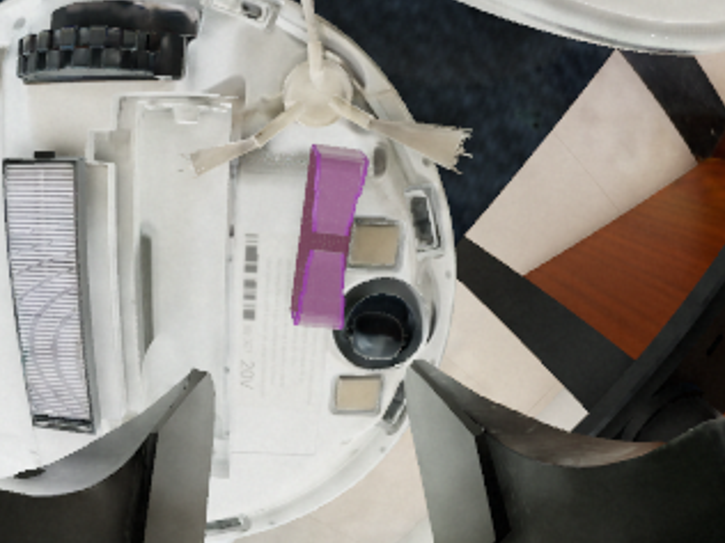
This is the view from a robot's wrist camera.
[request] need distance the pleated filter @ x=69, y=383 to point x=365, y=420
Tell me briefly.
[reply] From the pleated filter @ x=69, y=383 to point x=365, y=420 it is 0.162 m.
[request] need distance point x=106, y=349 to the purple scrub brush @ x=317, y=239
Tell me briefly.
[reply] From point x=106, y=349 to the purple scrub brush @ x=317, y=239 it is 0.126 m.
[request] need distance point x=604, y=72 to point x=524, y=104
Tell me briefly.
[reply] From point x=604, y=72 to point x=524, y=104 it is 1.058 m.
[request] need distance point x=698, y=303 to point x=3, y=138
Tell me briefly.
[reply] From point x=698, y=303 to point x=3, y=138 it is 0.368 m.
[request] Estimate how far from the lens the purple scrub brush @ x=317, y=239 is. Tell me briefly.
[reply] Measured from the camera, the purple scrub brush @ x=317, y=239 is 0.226 m away.
